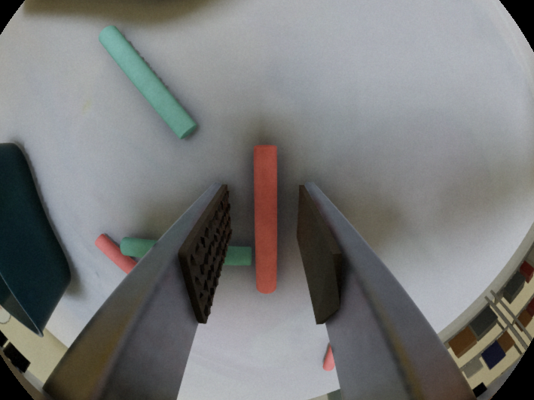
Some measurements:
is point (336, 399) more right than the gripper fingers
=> Yep
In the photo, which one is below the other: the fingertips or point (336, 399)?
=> Point (336, 399)
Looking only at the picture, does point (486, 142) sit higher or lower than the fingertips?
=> Higher
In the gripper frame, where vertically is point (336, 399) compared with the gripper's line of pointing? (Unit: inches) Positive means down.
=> 14.4
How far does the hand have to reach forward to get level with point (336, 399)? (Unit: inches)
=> 0.5
